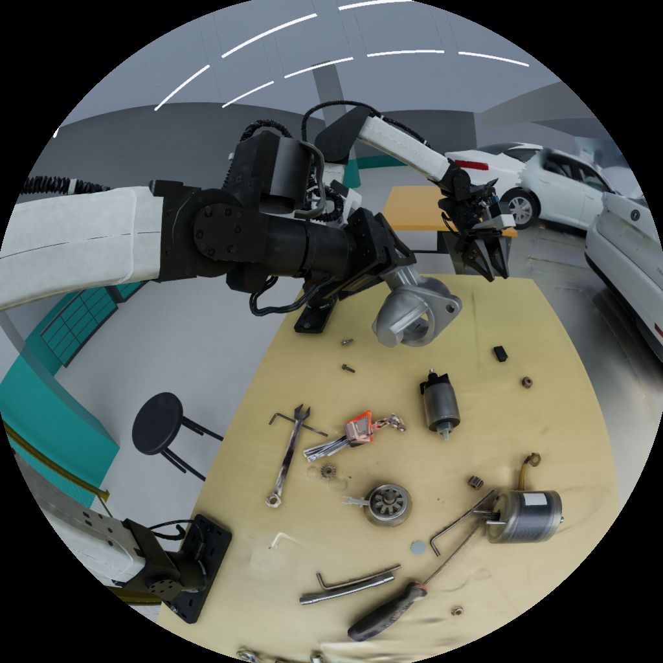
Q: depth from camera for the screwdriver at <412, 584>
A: The screwdriver at <412, 584> lies at roughly 14.0 centimeters from the camera.
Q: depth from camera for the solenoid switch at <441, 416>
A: The solenoid switch at <441, 416> lies at roughly 27.5 centimeters from the camera.
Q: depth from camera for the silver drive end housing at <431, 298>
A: The silver drive end housing at <431, 298> lies at roughly 24.8 centimeters from the camera.
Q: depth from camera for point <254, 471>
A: Point <254, 471> lies at roughly 30.8 centimeters from the camera.
